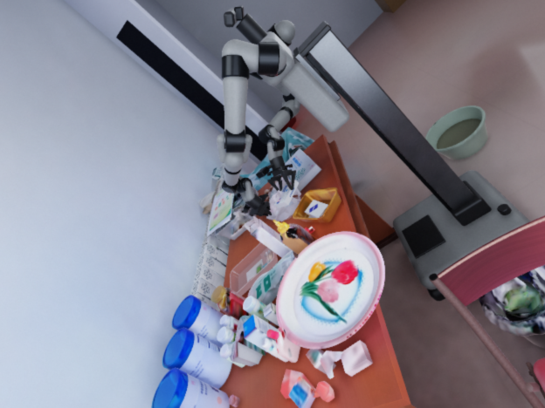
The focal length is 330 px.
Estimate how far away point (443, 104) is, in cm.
239.9
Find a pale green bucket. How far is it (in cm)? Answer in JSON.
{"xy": [463, 123], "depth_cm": 201.2}
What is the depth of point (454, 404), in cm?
124.9
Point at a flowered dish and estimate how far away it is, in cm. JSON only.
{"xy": [354, 268], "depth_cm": 91.1}
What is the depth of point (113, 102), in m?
2.132
